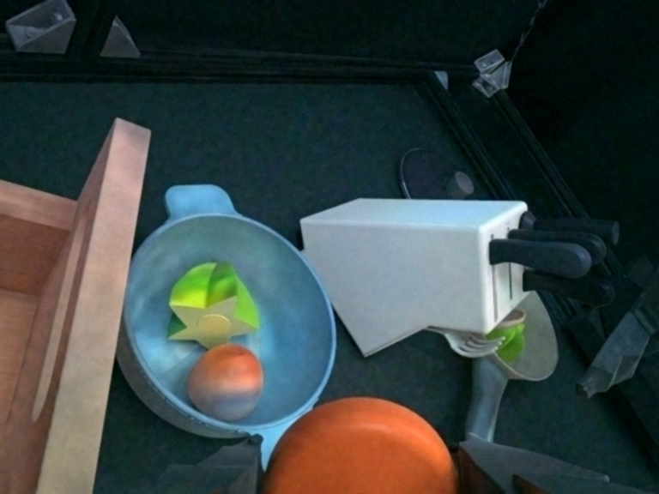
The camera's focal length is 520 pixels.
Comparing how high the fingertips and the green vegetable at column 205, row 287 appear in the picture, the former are lower.
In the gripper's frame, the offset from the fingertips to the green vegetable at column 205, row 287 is 7.4 cm to the left, 1.0 cm down and 18.1 cm forward.
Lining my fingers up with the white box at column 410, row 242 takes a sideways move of 4.4 cm to the right.
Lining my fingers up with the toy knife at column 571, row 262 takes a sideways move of 11.7 cm to the right.
